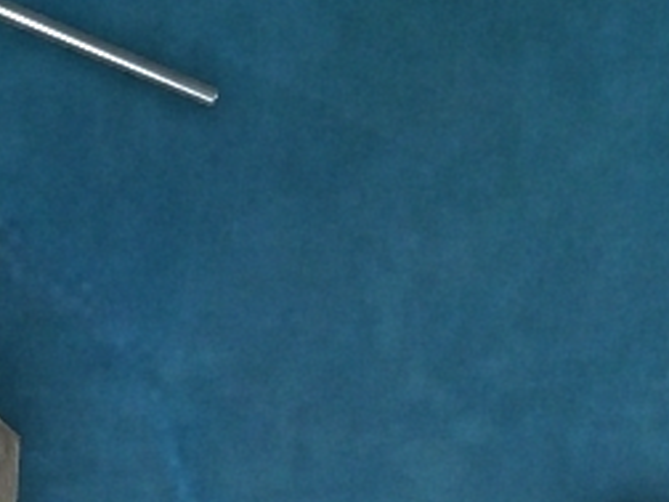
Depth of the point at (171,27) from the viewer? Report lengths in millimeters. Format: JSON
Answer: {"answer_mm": 210}
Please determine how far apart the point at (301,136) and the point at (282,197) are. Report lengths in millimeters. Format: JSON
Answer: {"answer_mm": 16}
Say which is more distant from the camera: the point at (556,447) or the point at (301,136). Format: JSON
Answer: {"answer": "point at (556,447)"}
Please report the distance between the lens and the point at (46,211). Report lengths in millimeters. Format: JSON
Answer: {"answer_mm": 212}
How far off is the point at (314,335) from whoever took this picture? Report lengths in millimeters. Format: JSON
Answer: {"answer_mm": 246}
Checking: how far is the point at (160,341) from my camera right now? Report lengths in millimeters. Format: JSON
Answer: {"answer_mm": 232}
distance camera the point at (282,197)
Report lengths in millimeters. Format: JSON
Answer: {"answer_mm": 231}
